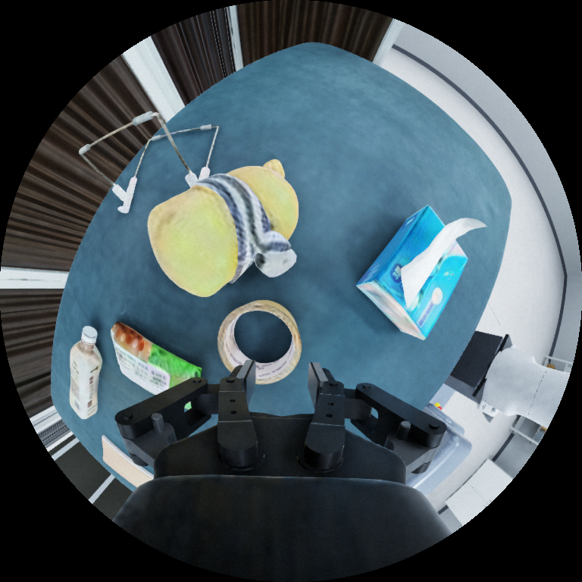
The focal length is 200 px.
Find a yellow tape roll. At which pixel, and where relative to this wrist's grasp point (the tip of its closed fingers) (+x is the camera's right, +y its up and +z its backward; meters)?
[237, 358], offset (-0.057, -0.017, -0.085)

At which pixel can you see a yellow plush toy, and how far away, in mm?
(188, 236), 147 mm

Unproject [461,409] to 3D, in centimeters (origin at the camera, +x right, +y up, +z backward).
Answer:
(144.4, -100.6, -105.1)

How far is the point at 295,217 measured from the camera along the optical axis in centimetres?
19.8

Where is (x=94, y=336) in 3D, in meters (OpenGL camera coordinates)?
(-0.329, -0.076, -0.215)

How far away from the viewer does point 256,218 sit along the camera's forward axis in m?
0.162

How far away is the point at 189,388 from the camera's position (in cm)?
8.6

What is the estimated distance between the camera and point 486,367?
0.893ft

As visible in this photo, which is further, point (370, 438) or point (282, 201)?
point (282, 201)

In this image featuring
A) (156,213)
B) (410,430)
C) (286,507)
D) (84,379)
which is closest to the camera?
(286,507)

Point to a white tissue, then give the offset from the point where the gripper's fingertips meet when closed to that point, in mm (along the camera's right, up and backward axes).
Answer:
(417, 275), offset (122, 78, -17)

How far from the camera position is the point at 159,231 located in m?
0.144

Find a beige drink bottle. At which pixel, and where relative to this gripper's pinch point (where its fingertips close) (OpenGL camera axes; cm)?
[92, 361], offset (-33.7, -5.9, -6.7)

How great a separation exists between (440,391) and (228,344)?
0.996 m

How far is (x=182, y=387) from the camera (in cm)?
8.5

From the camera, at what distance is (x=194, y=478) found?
0.74 inches

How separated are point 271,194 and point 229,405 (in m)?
0.165

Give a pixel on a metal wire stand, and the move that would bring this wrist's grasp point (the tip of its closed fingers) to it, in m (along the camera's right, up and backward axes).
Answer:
(129, 194), offset (-0.261, 0.224, -0.089)

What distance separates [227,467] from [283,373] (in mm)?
168

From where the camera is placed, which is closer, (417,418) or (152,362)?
(417,418)

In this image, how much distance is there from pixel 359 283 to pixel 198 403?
0.703 ft

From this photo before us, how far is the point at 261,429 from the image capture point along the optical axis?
63 mm
